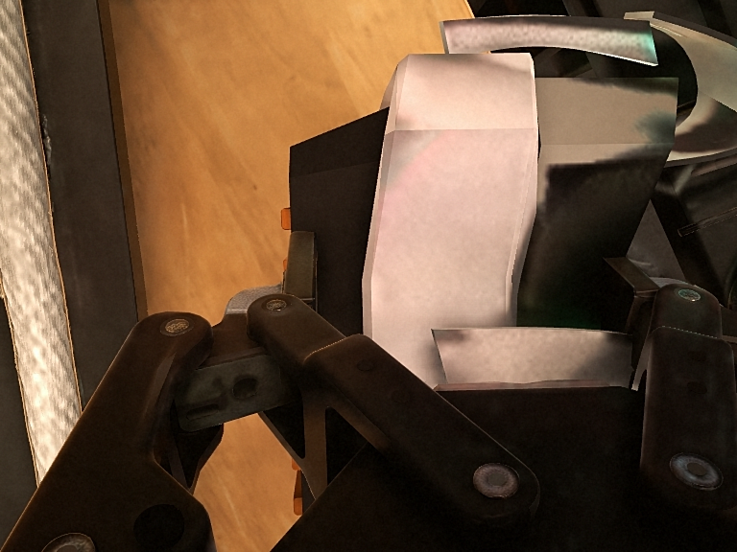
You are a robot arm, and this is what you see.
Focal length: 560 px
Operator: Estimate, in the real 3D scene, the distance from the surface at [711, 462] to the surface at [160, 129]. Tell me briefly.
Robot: Approximately 25.8 cm.
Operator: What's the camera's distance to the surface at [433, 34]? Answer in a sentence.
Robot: I'd estimate 27.0 cm.
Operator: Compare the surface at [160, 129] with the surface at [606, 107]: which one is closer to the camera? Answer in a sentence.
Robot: That's the surface at [606, 107].
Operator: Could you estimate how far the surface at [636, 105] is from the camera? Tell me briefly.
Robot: Looks like 14.5 cm.
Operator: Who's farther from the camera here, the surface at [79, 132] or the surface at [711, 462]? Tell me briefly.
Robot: The surface at [79, 132], by depth.
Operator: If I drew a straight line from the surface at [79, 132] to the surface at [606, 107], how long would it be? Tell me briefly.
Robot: About 18.0 cm apart.
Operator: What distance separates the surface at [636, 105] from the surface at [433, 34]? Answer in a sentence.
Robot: My estimate is 14.9 cm.
